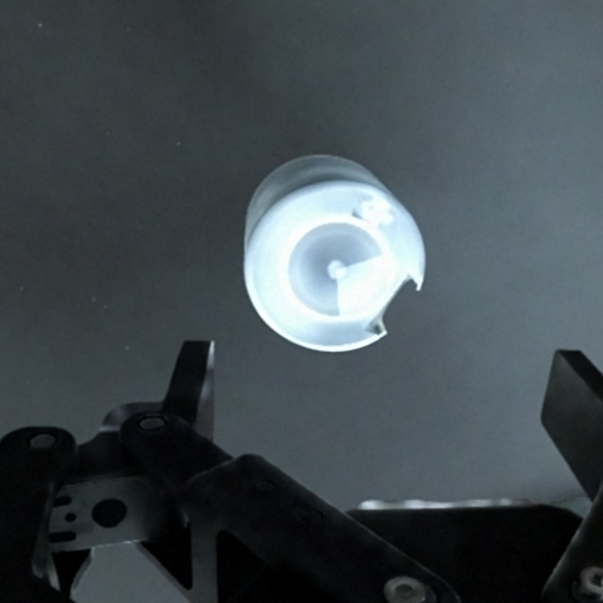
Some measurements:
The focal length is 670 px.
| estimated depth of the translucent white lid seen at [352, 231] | 8.3 in |
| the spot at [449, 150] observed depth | 9.9 in |
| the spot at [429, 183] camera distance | 10.1 in |
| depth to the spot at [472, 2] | 9.2 in |
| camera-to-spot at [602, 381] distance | 5.6 in |
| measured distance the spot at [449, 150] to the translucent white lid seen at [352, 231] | 2.8 in |
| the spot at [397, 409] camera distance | 11.5 in |
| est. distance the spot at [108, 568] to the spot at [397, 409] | 6.6 in |
